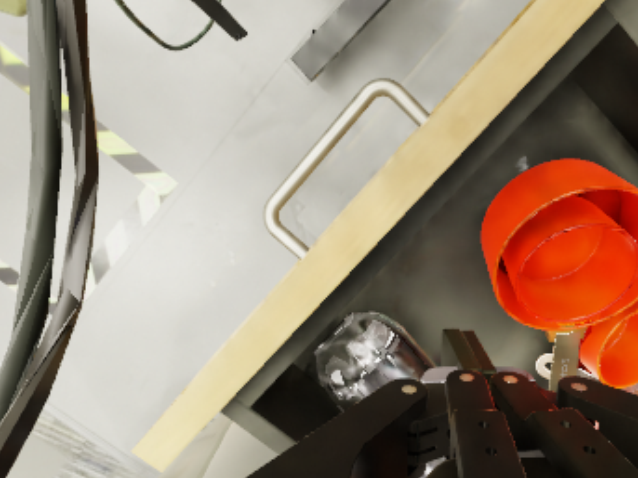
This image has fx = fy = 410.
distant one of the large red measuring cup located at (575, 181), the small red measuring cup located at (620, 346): the small red measuring cup
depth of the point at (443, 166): 6.5 inches
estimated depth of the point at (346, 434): 3.7 inches
